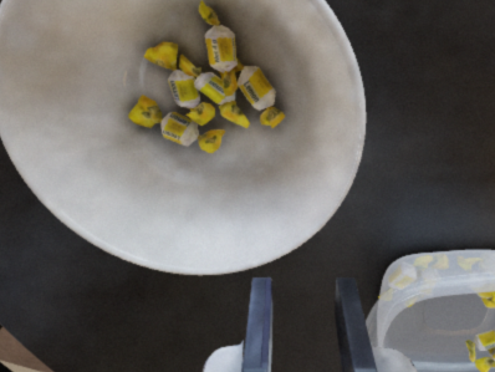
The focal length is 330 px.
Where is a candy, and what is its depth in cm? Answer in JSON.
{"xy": [270, 117], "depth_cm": 19.8}
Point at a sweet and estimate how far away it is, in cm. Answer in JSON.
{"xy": [488, 344], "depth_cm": 26.9}
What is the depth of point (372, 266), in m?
0.262
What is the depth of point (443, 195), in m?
0.235
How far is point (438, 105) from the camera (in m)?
0.209
